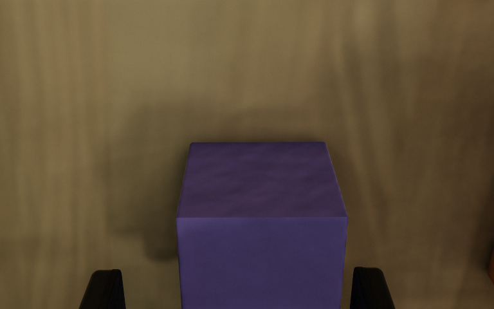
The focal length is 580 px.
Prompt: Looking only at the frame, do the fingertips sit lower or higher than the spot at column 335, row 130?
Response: Lower.

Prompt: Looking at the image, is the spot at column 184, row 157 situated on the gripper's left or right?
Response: Left.

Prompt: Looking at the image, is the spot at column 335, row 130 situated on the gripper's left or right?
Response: Right.

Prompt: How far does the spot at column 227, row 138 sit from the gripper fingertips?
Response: About 4.0cm.

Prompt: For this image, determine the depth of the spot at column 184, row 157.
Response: About 15.8cm.

